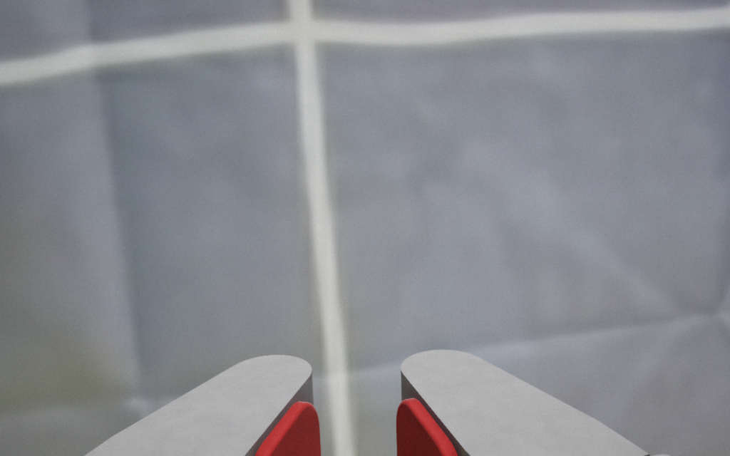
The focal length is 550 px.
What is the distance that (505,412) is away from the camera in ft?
0.327

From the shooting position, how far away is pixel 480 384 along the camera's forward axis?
0.111 m

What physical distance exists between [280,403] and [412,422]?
26 millimetres

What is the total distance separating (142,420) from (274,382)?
26mm

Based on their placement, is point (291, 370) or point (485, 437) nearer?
point (485, 437)

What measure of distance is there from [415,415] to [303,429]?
0.022 metres

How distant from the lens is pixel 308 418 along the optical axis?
0.360 ft

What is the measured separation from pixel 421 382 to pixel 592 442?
0.112ft

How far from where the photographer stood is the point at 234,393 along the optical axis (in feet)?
0.362

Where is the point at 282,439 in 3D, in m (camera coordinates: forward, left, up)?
(0.098, 0.015, -0.038)

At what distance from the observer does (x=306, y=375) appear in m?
0.117

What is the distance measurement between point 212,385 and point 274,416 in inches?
0.80

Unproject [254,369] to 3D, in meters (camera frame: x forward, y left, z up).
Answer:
(0.121, 0.024, -0.031)

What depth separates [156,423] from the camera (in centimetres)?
10.0

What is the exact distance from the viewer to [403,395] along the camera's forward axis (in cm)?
11.7

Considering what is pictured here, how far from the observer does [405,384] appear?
116mm

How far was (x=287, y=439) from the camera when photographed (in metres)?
0.100

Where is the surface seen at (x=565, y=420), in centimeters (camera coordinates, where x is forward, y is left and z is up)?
(9.6, -3.5, -3.4)

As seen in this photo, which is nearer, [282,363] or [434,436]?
[434,436]
